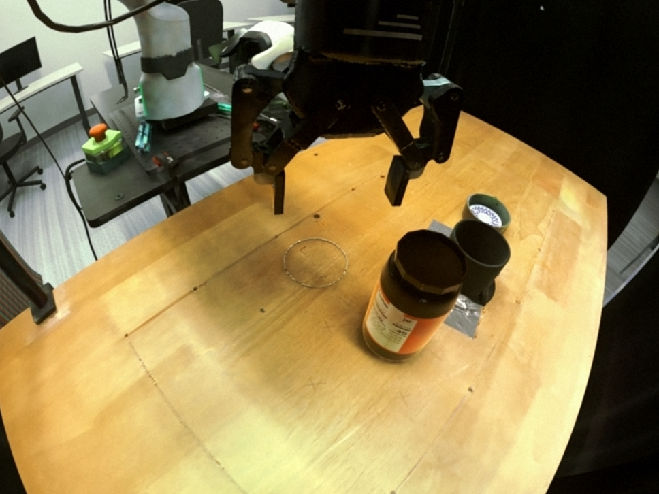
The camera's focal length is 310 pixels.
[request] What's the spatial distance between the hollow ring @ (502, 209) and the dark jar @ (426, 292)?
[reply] Estimated: 343 mm.
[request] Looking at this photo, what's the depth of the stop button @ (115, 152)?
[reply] About 511 mm.
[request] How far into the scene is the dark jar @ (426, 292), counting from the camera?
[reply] The depth is 219 mm.
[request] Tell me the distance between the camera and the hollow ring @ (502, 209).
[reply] I'd say 464 mm.
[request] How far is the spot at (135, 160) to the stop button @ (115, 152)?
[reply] The distance is about 50 mm.
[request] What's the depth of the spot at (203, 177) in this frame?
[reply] The camera is 1914 mm from the spot at (203, 177).
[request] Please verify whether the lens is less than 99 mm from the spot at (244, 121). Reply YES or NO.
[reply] NO.
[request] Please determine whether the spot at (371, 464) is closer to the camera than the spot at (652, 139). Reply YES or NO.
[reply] YES.
